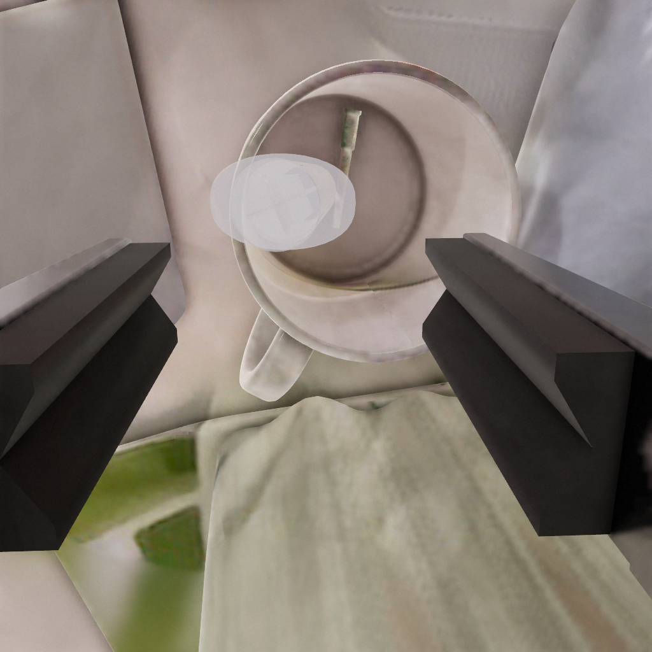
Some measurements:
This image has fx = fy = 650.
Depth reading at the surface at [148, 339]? approx. 11.3 cm
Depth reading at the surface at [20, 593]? approx. 32.4 cm
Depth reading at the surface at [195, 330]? approx. 29.2 cm
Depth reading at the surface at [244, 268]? approx. 18.2 cm
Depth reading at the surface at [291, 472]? approx. 24.9 cm
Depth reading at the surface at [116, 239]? approx. 12.2 cm
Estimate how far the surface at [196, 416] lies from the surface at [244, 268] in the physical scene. approx. 14.1 cm
